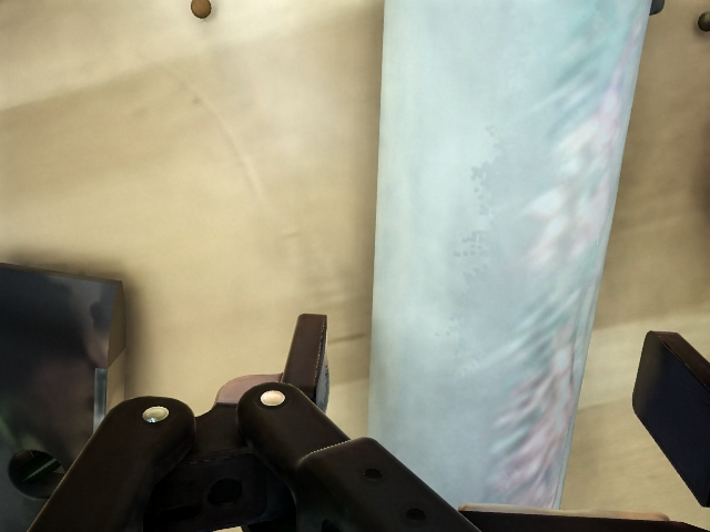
**camera to point x=95, y=511 distance pls
In centimetres, please. Roughly is fine.**
8

**Estimate how far from the lens point x=543, y=81 is. In centimetres, please. Roughly is fine.**
12

**How far into the scene is point x=478, y=132, counting from the camera, in centimetres? Roughly is fine.**
13

**Tell me the distance between point x=449, y=267 and point x=478, y=132. In centimetres, please. Roughly is fine.**
3

**Determine whether point x=449, y=267 is located at a distance greater than 10 cm from the camera.**
yes

